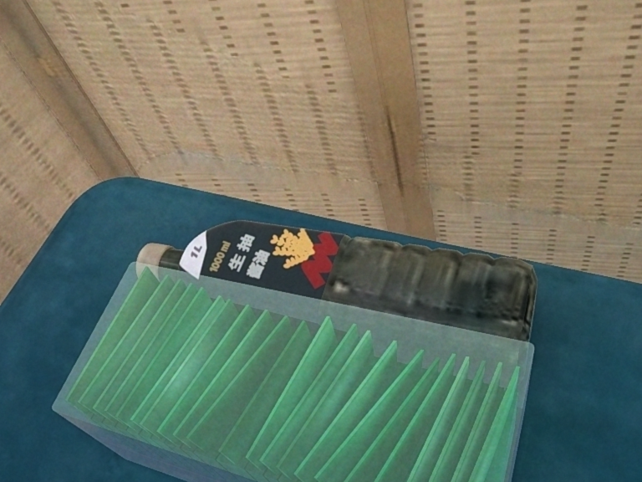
Question: Camera distance of the surface at [391, 141]? Roughly is fine.
Answer: Around 97cm

Question: please estimate depth for the surface at [122, 179]
Roughly is fine.
Answer: Around 60cm

Question: Work out how far the surface at [501, 305] is from the camera's viewpoint. Roughly is fine.
Answer: Around 38cm

Question: Which is more close to camera, the surface at [569, 257] or the surface at [590, 325]?
Answer: The surface at [590, 325]

Question: What is the depth value of the surface at [565, 20]? Roughly is fine.
Answer: Around 76cm

